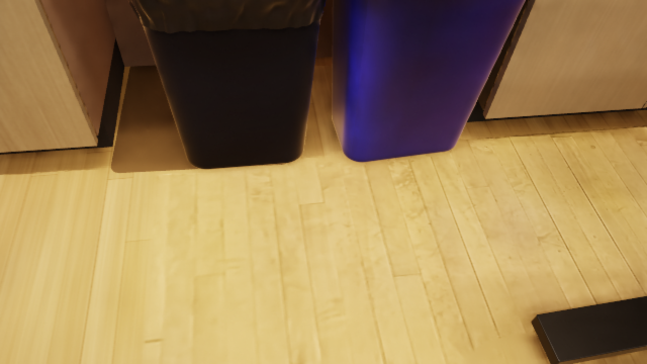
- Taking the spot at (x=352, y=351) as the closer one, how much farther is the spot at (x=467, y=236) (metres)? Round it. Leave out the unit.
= 0.18
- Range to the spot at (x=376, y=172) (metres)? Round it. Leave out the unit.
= 1.23
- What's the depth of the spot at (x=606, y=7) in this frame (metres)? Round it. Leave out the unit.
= 1.03
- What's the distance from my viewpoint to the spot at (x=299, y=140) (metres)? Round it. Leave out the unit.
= 1.17
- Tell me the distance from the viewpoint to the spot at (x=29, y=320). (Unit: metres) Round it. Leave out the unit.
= 0.94
